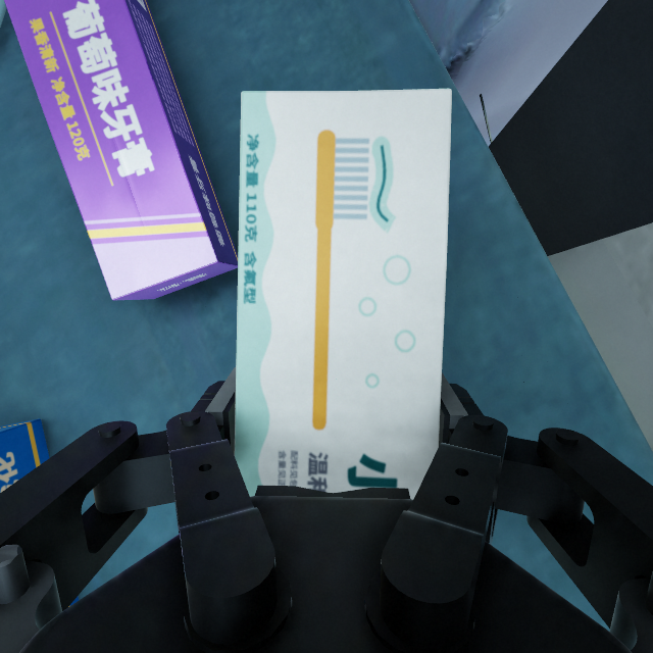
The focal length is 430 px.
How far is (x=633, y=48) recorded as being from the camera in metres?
0.26

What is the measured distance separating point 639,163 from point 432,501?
0.34 meters

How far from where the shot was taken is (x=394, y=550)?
6.0 cm

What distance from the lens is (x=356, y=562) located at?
69 mm

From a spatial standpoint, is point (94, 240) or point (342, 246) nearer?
point (342, 246)

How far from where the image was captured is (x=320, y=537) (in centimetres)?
7.4

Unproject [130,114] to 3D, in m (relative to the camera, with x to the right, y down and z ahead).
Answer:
(-0.091, -0.098, 0.200)

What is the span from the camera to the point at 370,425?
0.12 meters

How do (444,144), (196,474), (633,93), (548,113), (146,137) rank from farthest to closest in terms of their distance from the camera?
(548,113) > (633,93) > (146,137) > (444,144) > (196,474)

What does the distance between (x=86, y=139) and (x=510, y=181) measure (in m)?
0.42

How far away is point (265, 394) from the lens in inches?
4.82

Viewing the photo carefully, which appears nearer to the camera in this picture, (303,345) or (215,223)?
(303,345)

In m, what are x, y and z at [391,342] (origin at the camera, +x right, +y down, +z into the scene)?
(0.018, 0.004, 0.120)

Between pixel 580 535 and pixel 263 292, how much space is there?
0.321 ft

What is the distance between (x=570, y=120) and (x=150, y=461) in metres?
0.39

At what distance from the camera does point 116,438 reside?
0.341ft

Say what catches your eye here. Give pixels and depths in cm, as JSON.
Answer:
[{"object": "purple toothpaste box", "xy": [141, 224], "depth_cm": 20.0}]

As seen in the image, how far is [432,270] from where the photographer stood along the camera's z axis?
11.9cm
